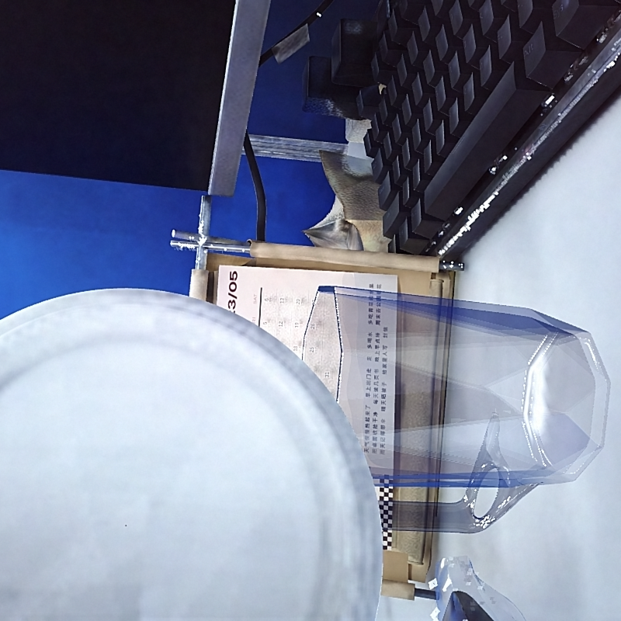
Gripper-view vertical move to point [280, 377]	up
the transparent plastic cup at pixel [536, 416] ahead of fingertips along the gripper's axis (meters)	0.158
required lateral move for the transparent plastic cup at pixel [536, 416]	right
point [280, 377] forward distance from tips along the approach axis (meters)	0.018
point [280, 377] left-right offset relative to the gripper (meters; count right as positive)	0.021
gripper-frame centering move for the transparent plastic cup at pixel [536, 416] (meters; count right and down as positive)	[0.126, 0.074]
